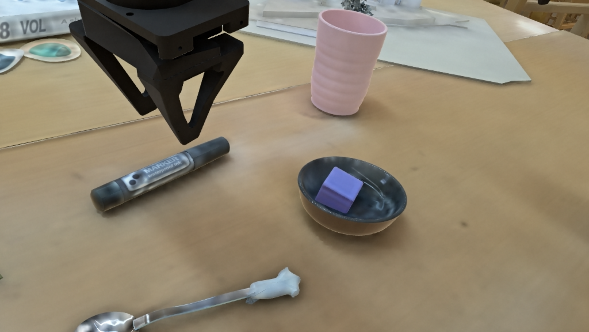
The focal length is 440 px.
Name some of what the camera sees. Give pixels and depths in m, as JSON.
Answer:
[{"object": "purple block", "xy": [337, 195], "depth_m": 0.356}, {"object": "pink plastic cup", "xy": [339, 85], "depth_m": 0.494}, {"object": "teal sticker", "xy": [38, 50], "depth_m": 0.526}, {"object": "silver spoon", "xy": [274, 289], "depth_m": 0.296}, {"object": "dark grey marker", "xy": [139, 182], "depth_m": 0.349}]

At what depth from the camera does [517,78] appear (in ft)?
2.351

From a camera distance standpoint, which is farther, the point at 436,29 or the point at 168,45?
the point at 436,29

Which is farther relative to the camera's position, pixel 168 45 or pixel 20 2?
pixel 20 2

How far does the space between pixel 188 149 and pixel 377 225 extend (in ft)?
0.575

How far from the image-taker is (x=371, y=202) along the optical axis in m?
0.380

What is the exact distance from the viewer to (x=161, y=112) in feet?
0.907

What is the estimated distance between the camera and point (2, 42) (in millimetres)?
525

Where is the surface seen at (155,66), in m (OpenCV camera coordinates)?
(-0.073, -0.052, 0.232)

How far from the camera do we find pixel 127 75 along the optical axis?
30.3 centimetres

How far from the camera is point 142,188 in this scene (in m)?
0.351

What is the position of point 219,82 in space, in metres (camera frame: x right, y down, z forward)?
(-0.049, -0.054, 0.287)

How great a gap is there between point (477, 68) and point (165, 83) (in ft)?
2.018

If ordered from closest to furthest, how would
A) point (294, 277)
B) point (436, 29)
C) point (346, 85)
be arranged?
1. point (294, 277)
2. point (346, 85)
3. point (436, 29)

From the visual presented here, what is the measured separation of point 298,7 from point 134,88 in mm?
527

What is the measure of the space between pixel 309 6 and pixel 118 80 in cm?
56.4

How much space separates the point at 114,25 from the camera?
0.794ft

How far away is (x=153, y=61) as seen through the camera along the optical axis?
0.232 m
